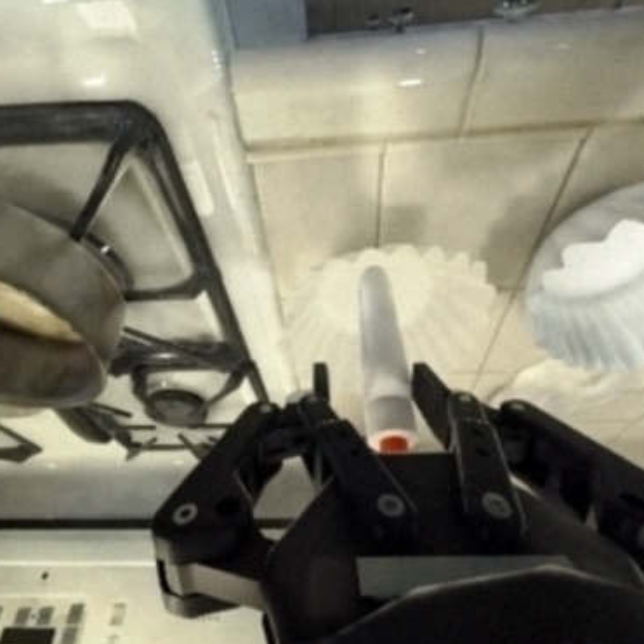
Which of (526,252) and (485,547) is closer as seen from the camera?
(485,547)

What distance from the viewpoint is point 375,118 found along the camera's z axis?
0.16m

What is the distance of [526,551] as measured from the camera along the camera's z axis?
0.222ft

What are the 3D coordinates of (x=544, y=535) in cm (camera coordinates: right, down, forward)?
(5.2, 5.0, 7.2)

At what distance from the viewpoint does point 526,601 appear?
0.04m

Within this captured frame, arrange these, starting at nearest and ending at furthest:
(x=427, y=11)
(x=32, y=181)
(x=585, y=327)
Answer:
1. (x=32, y=181)
2. (x=585, y=327)
3. (x=427, y=11)

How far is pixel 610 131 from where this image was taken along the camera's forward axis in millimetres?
164

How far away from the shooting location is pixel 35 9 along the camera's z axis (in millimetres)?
136

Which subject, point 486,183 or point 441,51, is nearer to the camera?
point 441,51

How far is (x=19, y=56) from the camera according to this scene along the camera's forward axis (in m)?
0.15

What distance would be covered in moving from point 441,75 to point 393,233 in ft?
0.28

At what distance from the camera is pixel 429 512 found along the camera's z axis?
77 millimetres

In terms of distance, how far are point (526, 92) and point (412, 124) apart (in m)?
0.06

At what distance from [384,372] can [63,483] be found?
64.4 cm

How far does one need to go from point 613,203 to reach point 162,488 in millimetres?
636

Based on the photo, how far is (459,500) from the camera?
8.1 cm

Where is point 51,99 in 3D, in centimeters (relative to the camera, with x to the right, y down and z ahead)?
(-14.6, -12.0, 16.3)
